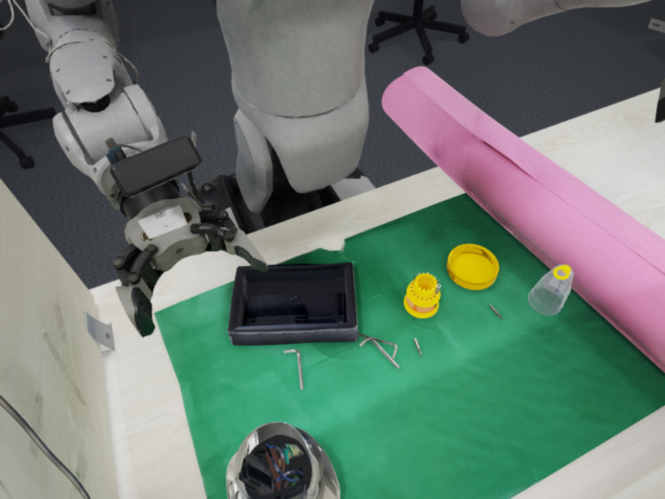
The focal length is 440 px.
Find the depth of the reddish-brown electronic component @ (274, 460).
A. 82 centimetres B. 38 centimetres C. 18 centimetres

B

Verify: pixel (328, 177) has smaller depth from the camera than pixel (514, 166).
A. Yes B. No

B

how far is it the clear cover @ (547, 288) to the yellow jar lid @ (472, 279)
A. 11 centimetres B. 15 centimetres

A

